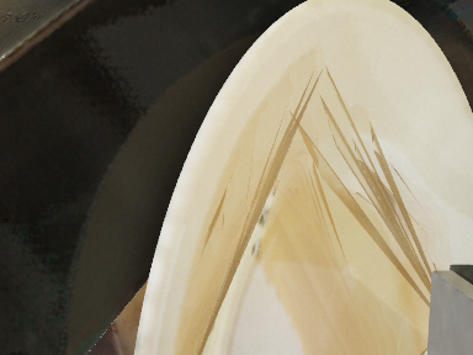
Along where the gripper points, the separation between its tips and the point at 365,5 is 12.9 cm.
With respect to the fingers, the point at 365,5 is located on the right.
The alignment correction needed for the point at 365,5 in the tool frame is 5.0 cm to the right and 6.2 cm up.
